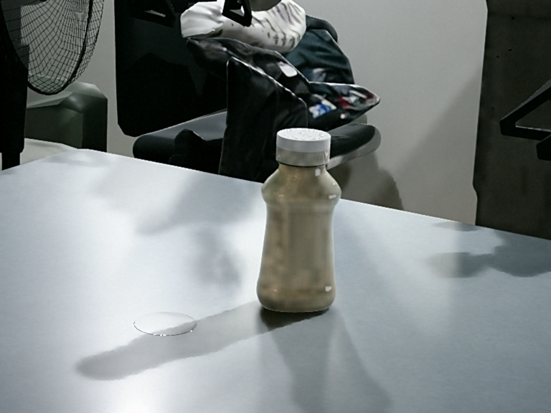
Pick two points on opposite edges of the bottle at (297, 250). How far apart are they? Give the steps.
Real size ≈ 11.4 cm
Endpoints: (295, 311), (302, 165)
Size in the image = √((302 − 295)² + (311 − 165)²) = 146 px
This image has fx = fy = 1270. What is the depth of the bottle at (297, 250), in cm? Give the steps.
Depth = focal length × real size ÷ size in the image = 1270 × 11.4 ÷ 146 = 99.2 cm
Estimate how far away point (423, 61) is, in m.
3.156
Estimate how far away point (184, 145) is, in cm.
291.7
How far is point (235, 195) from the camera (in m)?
1.275
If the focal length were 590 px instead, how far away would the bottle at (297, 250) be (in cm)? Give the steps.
Depth = focal length × real size ÷ size in the image = 590 × 11.4 ÷ 146 = 46.1 cm
